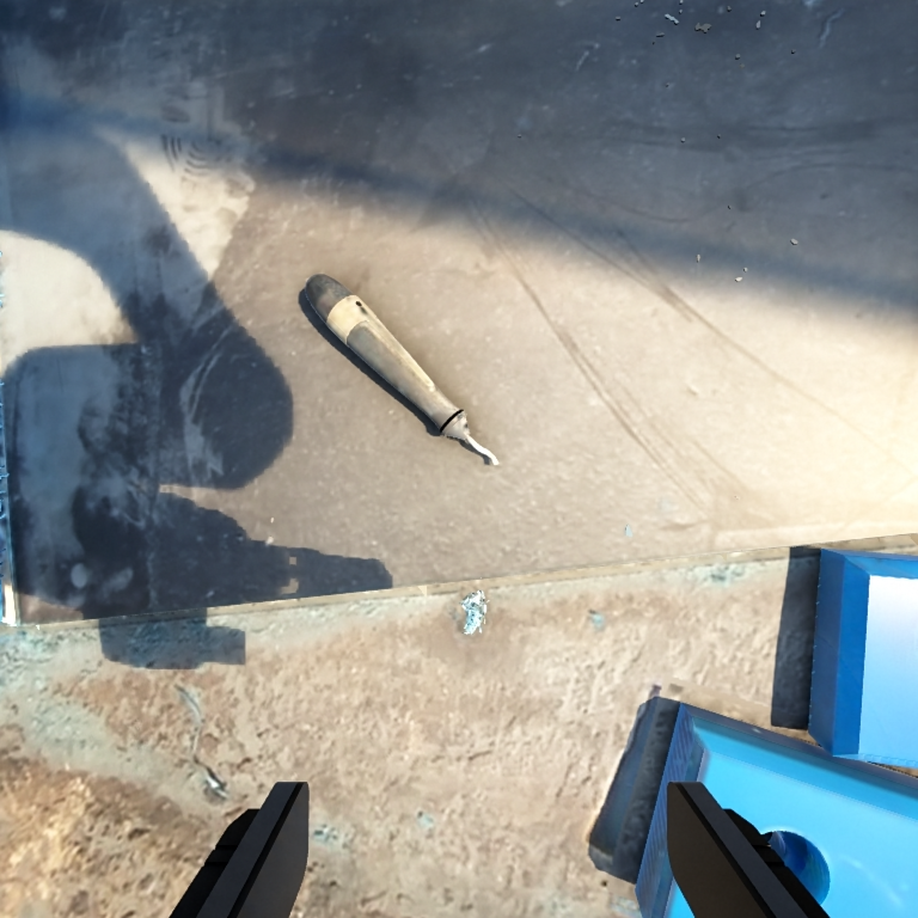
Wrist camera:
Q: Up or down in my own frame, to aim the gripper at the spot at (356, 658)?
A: Down
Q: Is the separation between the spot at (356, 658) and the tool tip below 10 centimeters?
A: No
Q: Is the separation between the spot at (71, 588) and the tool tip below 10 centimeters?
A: No
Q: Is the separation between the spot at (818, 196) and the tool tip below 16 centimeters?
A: No
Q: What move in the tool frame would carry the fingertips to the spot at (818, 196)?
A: Right: 18.5 centimeters, up: 23.0 centimeters, forward: 12.7 centimeters
